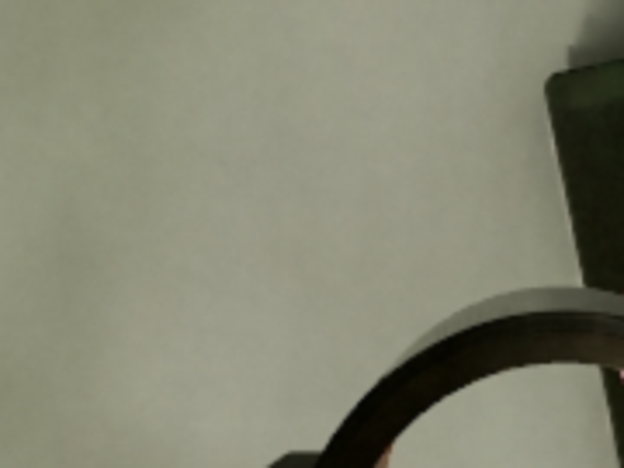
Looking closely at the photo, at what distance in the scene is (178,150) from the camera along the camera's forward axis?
0.888 ft

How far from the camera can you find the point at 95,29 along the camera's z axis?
0.900 feet

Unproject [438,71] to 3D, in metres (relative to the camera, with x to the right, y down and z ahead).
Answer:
(0.033, -0.043, 0.255)

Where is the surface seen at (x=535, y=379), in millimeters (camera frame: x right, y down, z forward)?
(58, 38, 252)

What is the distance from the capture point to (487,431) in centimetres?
25.5

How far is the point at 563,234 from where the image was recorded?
24.9 centimetres

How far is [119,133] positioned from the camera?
10.78 inches

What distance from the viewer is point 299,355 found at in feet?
0.871

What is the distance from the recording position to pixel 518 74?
0.250 m

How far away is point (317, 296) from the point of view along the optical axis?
26.4 cm

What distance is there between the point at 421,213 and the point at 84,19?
0.337 feet

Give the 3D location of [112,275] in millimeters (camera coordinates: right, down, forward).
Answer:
(-50, 10, 275)

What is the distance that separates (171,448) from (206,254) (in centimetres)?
5.1

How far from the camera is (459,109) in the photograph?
25.4 centimetres
